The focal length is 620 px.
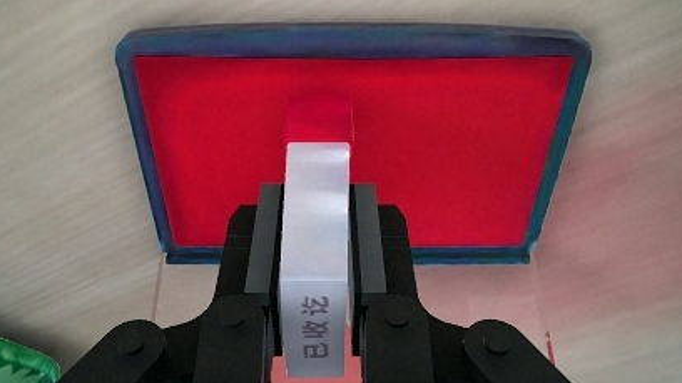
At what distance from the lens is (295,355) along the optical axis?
0.136 meters

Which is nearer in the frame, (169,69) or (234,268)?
(234,268)

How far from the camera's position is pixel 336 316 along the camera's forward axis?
128 millimetres

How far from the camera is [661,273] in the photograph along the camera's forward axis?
23.0 centimetres

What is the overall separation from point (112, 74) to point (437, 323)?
112 mm

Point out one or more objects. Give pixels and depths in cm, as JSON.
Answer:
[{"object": "white stamp", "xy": [315, 321], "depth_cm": 12.9}]

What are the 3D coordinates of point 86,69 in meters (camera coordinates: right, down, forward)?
(-0.071, -0.034, 0.172)

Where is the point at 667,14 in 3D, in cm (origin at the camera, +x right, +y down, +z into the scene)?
(8.6, -4.6, 16.4)

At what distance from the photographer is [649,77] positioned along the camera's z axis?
17.7 cm

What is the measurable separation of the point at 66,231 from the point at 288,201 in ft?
0.364

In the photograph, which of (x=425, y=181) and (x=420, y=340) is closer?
(x=420, y=340)

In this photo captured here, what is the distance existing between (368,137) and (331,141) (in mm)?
27

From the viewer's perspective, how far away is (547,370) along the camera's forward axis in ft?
0.369

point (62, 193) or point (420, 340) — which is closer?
point (420, 340)

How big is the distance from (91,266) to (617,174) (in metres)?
0.182

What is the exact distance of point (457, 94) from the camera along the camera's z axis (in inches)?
6.70

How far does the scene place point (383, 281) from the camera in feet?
0.423

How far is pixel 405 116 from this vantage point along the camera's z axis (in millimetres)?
174
